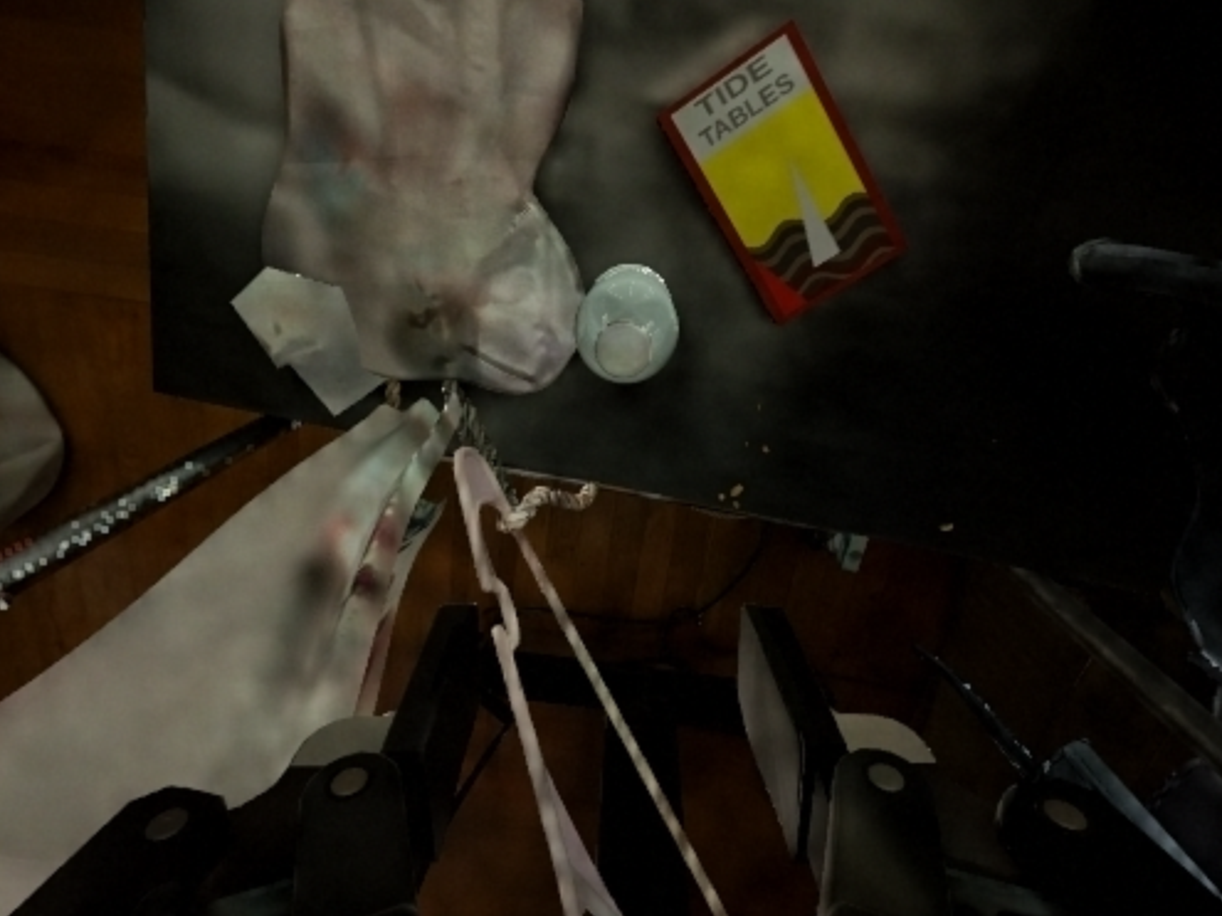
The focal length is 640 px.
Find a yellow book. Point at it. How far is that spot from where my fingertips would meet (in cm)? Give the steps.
Where the fingertips would meet: pixel (611, 639), depth ~ 13.0 cm
Yellow book: pixel (741, 129), depth ~ 45.7 cm
Ahead = object depth - fingertip depth = 45.7 - 13.0 = 32.7 cm
Right of the fingertips ~ 9.8 cm
Down from the fingertips ~ -25.4 cm
Straight-line distance = sqrt(ahead**2 + right**2 + down**2) = sqrt(32.7**2 + 9.8**2 + (-25.4)**2) = 42.5 cm
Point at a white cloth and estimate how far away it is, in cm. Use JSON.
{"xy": [453, 95], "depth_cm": 44.0}
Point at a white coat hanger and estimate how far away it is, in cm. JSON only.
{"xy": [475, 487], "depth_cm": 38.8}
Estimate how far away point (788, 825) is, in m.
0.10
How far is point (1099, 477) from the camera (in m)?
0.54
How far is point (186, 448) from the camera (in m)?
1.07
